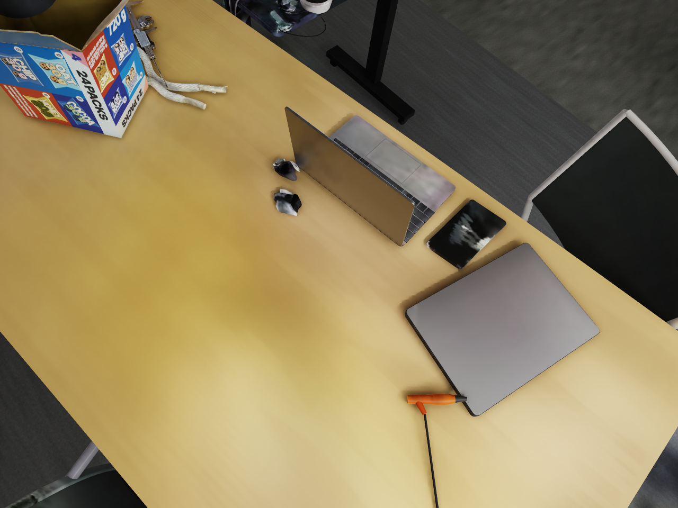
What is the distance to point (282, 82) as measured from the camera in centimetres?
119.0

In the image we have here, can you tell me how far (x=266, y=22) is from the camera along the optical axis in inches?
52.42

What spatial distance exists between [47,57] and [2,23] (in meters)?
0.176

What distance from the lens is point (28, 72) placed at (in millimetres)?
932

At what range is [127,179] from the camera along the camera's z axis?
102.2 centimetres

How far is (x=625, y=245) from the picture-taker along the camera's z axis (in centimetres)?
111.0

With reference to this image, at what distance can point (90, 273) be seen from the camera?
3.016 ft

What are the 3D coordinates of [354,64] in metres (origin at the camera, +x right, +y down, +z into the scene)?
(0.083, -1.047, 2.543)

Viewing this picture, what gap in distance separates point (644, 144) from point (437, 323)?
24.93 inches

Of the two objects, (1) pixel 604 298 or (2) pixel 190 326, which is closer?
(2) pixel 190 326

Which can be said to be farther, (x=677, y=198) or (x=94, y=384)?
(x=677, y=198)

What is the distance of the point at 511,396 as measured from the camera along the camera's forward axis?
0.886 meters

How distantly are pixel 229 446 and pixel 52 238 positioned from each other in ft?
1.830

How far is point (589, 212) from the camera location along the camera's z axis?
3.913ft

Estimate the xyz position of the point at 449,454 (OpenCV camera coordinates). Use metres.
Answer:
(0.200, 0.361, 0.831)

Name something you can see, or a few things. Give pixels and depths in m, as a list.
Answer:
- black tablet (463, 244): 1.015 m
- closed laptop (507, 335): 0.923 m
- open laptop (351, 163): 0.843 m
- silver calipers (140, 34): 1.199 m

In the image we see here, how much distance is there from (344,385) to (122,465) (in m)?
0.401
